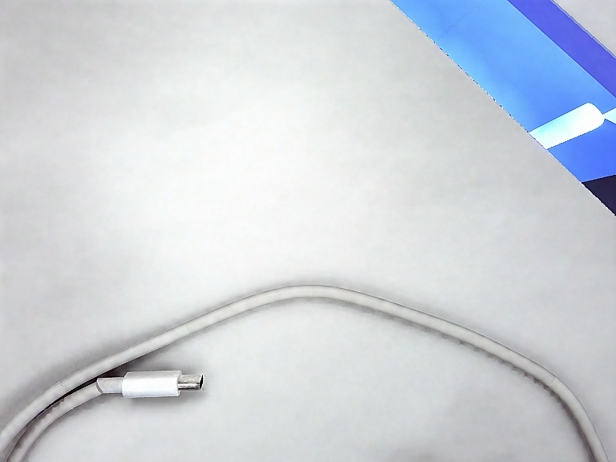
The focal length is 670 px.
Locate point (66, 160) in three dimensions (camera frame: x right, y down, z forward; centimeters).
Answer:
(-8.2, -2.4, 22.7)

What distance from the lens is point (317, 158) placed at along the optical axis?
0.757ft

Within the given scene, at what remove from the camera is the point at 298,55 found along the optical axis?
23.6 centimetres

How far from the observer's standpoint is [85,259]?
222mm

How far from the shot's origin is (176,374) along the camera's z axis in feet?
0.69

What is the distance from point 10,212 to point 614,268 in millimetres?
205

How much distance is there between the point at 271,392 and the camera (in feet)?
0.71

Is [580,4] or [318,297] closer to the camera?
[318,297]

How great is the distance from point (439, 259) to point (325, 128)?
60 millimetres

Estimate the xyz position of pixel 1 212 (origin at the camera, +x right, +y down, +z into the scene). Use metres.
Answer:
(-0.103, -0.006, 0.223)

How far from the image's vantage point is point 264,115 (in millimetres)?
232

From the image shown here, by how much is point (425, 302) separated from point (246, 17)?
0.12 metres

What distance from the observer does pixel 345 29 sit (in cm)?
23.8

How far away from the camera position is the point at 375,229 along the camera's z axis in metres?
0.23

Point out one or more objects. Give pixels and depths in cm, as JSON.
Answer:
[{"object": "white charging cable", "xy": [470, 338], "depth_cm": 21.8}]

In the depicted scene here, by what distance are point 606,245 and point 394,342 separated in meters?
0.08

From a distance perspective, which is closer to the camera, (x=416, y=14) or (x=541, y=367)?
(x=541, y=367)
